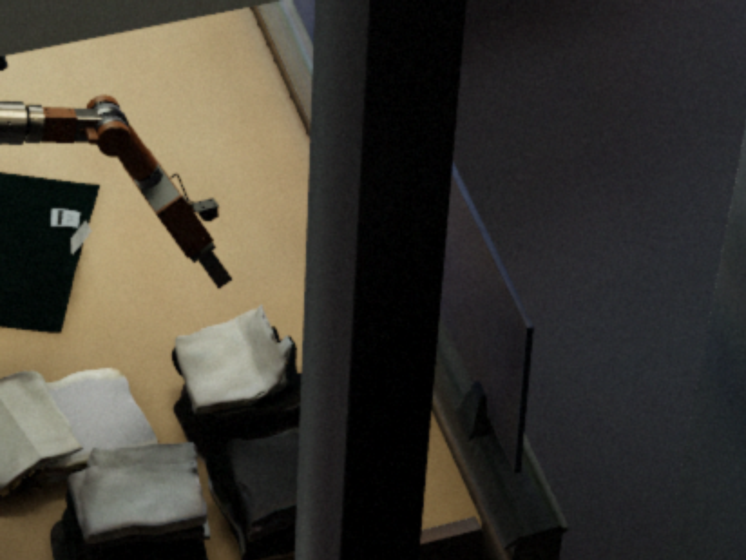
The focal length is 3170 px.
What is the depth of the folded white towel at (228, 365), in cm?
441.0
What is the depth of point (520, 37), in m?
6.14
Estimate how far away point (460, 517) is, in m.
4.40
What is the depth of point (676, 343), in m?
5.64
